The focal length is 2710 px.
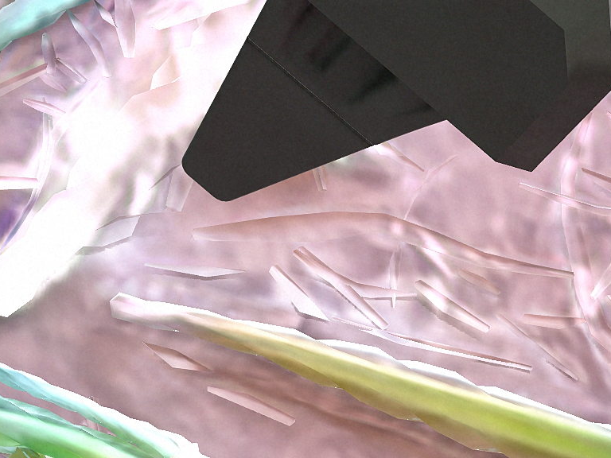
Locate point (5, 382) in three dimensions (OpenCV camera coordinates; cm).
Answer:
(-8.7, 4.4, 78.3)

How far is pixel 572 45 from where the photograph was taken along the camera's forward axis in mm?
375

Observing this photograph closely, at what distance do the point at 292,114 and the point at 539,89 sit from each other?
0.301 feet

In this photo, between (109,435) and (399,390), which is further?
(399,390)

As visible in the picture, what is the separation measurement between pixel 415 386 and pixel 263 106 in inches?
15.35

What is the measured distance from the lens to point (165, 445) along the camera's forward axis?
2.587 feet

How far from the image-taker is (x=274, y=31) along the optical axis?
45.3 centimetres

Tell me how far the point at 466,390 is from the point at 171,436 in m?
0.105

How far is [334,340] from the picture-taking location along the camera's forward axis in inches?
33.52

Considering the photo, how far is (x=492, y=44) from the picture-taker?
1.236ft

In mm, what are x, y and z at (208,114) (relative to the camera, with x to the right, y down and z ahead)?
(-17, -20, 470)

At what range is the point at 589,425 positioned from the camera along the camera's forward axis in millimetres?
847

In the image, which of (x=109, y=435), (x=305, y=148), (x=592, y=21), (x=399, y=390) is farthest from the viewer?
(x=399, y=390)

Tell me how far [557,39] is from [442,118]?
0.246 feet

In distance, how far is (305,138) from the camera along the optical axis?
0.464 meters

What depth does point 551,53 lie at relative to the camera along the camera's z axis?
1.231ft

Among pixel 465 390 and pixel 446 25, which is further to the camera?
pixel 465 390
